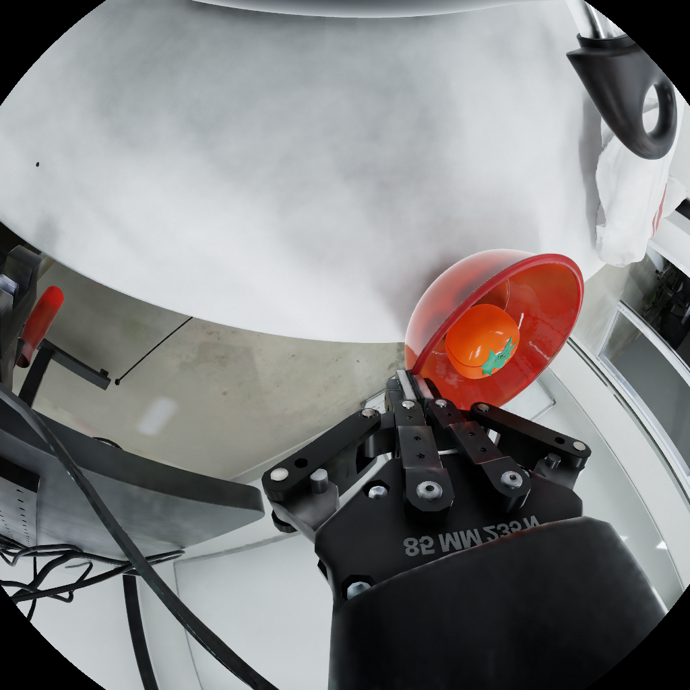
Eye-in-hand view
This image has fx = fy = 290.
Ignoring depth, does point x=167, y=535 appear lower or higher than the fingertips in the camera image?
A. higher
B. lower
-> B.
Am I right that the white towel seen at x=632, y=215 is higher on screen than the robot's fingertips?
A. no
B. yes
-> B.
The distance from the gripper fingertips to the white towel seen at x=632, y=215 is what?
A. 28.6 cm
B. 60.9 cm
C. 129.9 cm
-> A.
